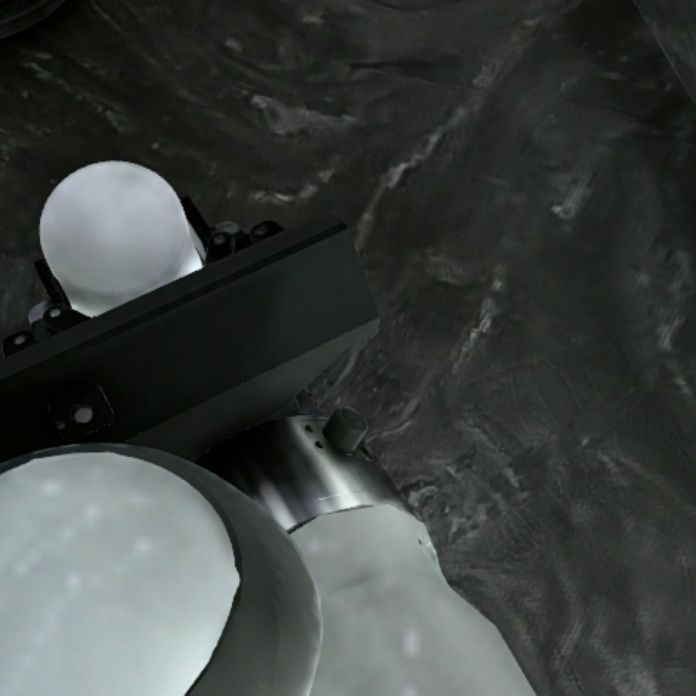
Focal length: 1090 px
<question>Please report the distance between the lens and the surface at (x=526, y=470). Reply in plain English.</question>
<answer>0.630m.</answer>
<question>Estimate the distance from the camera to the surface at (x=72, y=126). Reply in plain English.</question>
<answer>It's 0.592m away.</answer>
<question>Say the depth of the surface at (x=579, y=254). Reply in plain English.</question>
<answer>Estimated at 0.649m.</answer>
